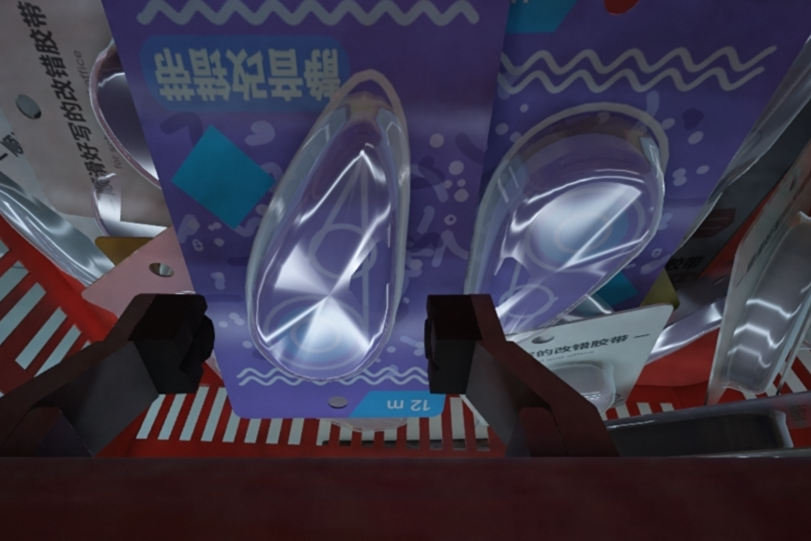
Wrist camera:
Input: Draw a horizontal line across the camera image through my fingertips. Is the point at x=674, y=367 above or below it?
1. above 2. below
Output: 2
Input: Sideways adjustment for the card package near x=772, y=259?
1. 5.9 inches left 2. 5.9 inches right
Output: 2
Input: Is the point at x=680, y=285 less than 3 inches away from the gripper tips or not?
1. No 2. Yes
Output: 1
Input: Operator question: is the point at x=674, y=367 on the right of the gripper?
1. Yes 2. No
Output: 1
